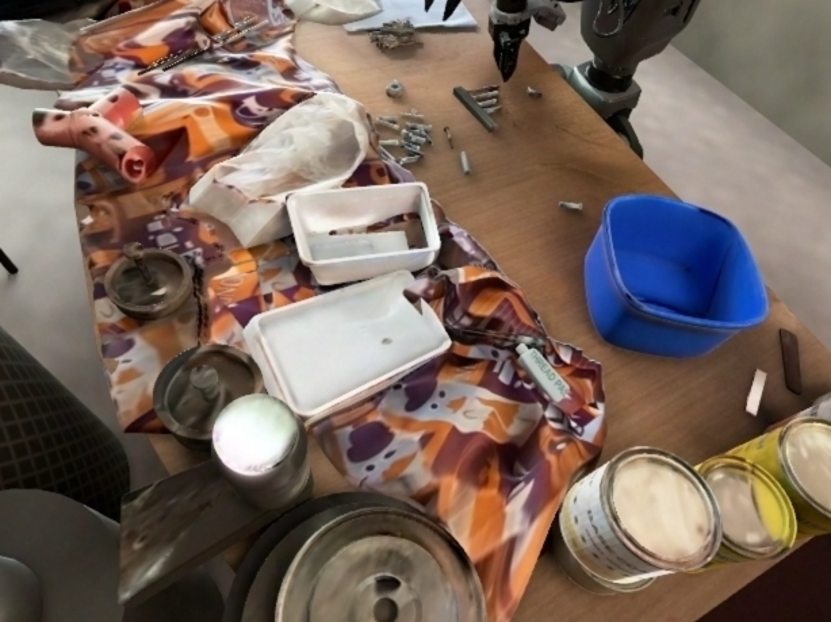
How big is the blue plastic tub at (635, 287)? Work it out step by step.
Physical span ≈ 22.0 cm
Edges: (676, 200), (676, 358)
Apparent span = 358 - 200 = 158 px
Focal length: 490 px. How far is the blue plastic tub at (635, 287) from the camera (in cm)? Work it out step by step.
Depth = focal length × physical span / apparent span = 490 × 22.0 / 158 = 68.2 cm
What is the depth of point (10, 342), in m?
0.811
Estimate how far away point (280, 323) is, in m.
0.602
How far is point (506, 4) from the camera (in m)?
0.770
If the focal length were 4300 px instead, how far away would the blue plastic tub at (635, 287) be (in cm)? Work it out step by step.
Depth = focal length × physical span / apparent span = 4300 × 22.0 / 158 = 598.7 cm
